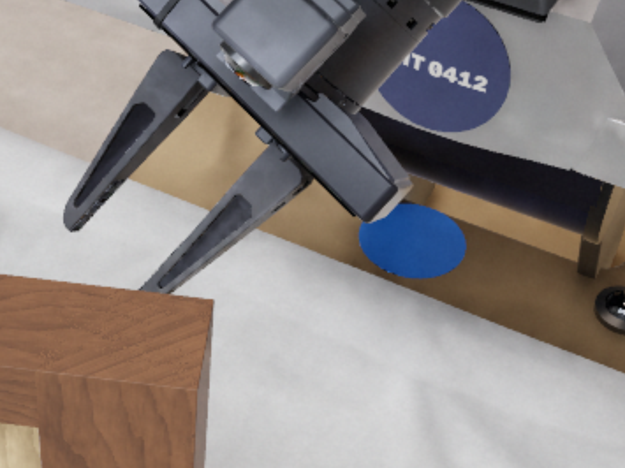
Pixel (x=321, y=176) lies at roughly 17.8 inches from the camera.
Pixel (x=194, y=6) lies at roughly 17.9 inches from the camera.
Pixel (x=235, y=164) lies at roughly 40.7 inches from the camera.
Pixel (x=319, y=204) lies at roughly 39.7 inches from the camera.
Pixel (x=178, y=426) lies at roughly 12.3 inches from the camera.
